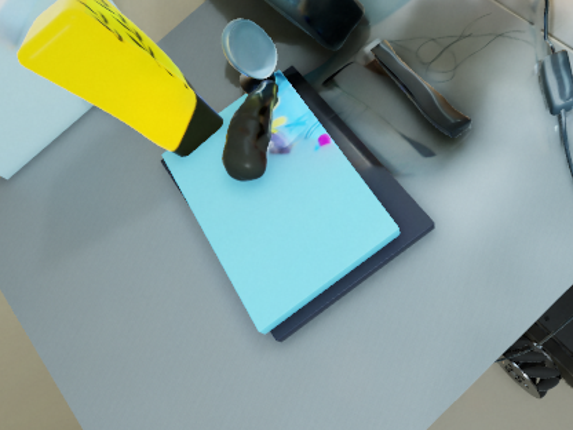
Say the depth of the yellow container @ 86,53.

492 millimeters.

Say the depth of the light blue box @ 323,210.

497 millimeters.

Say the depth of the dark cord switch @ 559,77.

481 millimeters.

Say the depth of the point at 387,84.

580 millimeters.

